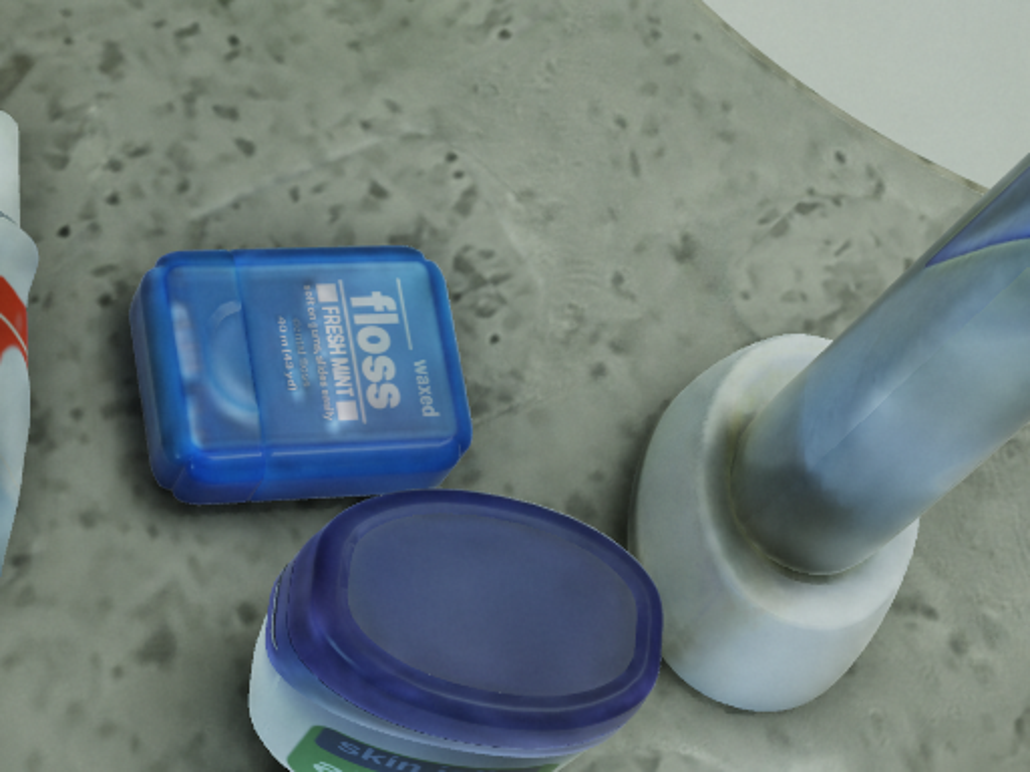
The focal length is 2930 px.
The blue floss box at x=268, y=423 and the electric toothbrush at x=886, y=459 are 99 millimeters apart.
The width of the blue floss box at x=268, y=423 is 53 millimeters.
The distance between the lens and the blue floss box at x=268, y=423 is 467 millimeters.
